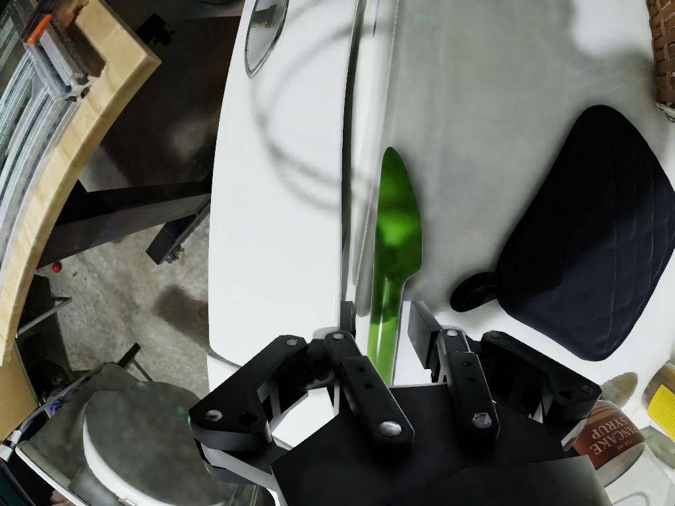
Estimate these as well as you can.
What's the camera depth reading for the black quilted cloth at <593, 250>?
Approximately 15.9 centimeters.

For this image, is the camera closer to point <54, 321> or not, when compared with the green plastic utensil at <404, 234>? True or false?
False.

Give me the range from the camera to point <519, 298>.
Approximately 16.6 centimeters.

